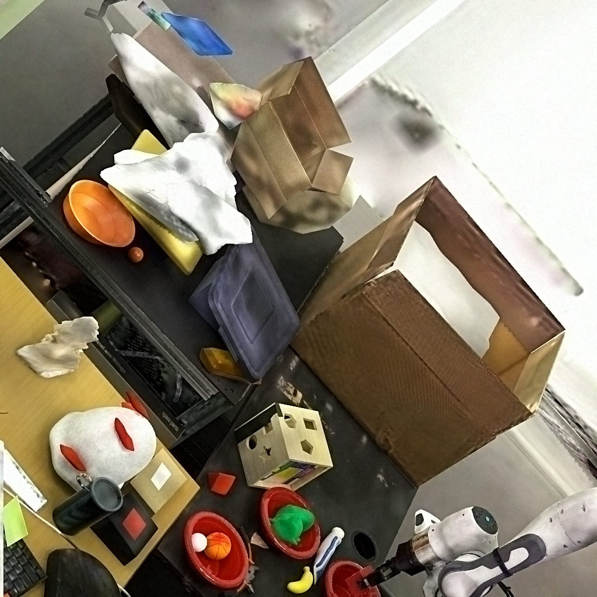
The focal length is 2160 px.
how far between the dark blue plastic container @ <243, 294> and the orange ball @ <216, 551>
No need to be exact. 0.6 metres
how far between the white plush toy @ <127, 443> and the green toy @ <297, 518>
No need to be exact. 0.6 metres
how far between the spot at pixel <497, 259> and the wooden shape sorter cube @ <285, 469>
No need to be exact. 0.9 metres
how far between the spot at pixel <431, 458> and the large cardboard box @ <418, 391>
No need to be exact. 0.2 metres
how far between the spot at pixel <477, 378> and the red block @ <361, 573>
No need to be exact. 0.6 metres
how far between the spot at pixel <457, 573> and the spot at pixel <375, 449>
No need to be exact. 0.8 metres
